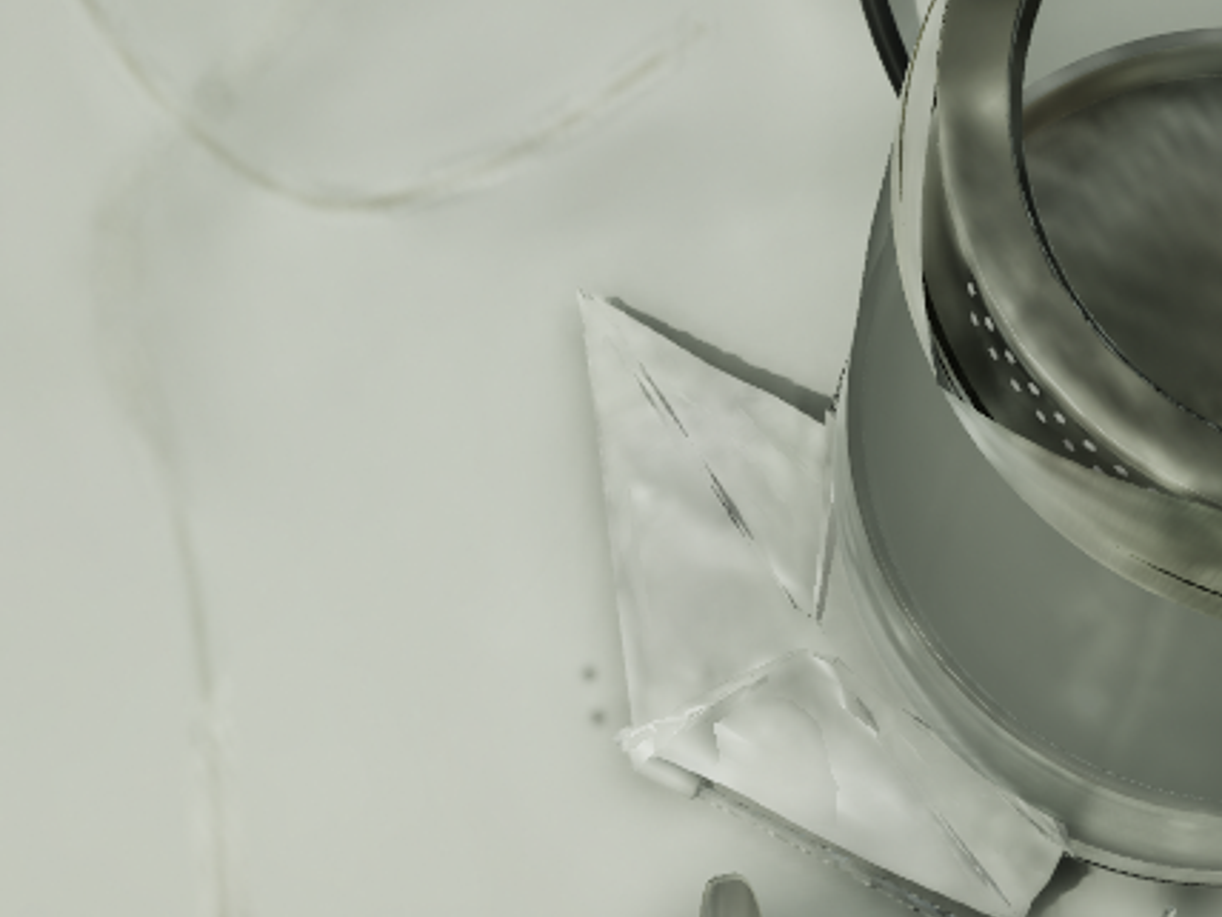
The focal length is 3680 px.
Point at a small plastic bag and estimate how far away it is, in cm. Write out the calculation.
Pixel: (769, 629)
Opposite edges: (582, 324), (888, 871)
Apparent span = sqrt((888 - 582)**2 + (871 - 324)**2) = 627 px
Real span ~ 12.4 cm
Depth = focal length * real span / apparent span = 3680 * 12.4 / 627 = 72.8 cm
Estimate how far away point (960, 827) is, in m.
0.702
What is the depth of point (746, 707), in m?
0.709
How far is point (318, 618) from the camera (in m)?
0.717
